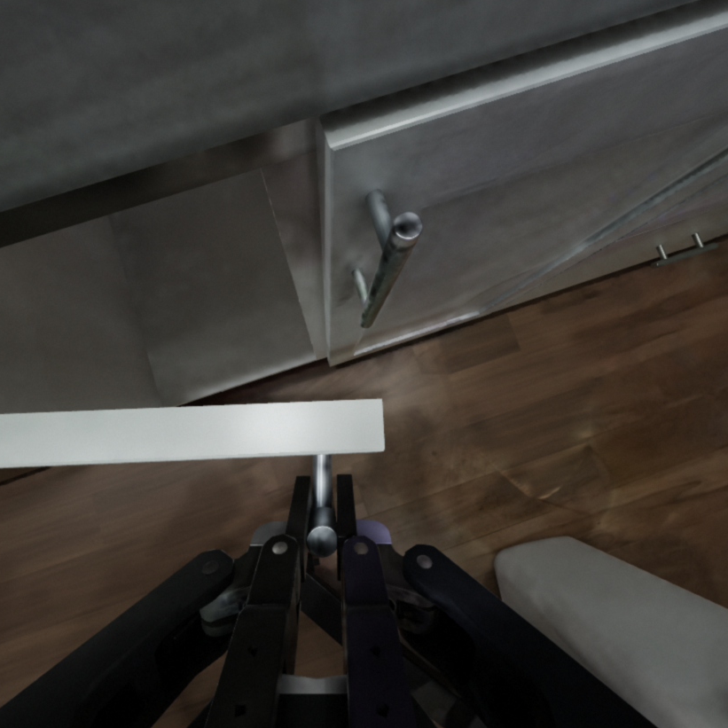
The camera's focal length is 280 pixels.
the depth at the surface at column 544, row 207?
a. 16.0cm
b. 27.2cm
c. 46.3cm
b. 27.2cm
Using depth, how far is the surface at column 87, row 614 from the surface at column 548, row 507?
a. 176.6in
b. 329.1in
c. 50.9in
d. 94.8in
c. 50.9in
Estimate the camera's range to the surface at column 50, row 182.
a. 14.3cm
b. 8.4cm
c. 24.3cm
b. 8.4cm
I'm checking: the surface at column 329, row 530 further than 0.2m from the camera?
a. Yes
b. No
b. No
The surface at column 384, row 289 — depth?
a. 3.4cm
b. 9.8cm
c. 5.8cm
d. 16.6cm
d. 16.6cm
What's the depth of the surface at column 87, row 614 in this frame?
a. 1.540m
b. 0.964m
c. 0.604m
c. 0.604m
